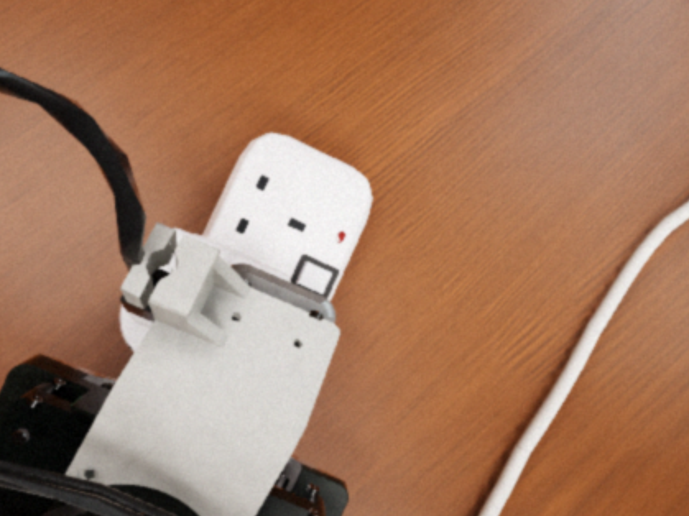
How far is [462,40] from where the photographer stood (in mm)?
316

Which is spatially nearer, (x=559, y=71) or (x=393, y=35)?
(x=393, y=35)

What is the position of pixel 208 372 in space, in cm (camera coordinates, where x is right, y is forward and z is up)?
(-3.9, 15.2, -3.2)

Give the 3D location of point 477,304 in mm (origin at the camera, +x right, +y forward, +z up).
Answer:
(77, 311, -27)

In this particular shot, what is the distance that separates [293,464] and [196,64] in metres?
0.205

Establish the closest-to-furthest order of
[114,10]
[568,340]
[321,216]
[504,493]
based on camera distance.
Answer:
[321,216] → [114,10] → [504,493] → [568,340]

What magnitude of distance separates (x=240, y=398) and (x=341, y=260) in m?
0.111

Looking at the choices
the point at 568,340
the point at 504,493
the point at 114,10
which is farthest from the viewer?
the point at 568,340

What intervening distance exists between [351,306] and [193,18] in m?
0.175

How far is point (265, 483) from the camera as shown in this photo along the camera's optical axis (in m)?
0.151

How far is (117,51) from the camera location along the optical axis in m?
0.272

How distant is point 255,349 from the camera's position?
0.157 m

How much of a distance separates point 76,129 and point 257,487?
0.105 m

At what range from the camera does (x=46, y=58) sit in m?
0.264

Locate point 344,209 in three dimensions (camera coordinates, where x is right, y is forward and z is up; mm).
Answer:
(0, 253, 23)

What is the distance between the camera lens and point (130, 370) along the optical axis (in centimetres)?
14.7

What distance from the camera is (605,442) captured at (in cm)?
32.7

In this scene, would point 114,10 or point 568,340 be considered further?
point 568,340

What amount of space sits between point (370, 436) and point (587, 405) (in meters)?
0.136

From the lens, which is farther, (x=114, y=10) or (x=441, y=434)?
(x=441, y=434)

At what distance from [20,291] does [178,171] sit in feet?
0.313

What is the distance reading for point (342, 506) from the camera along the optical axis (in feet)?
0.627

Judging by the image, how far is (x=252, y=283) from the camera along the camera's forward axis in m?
0.170
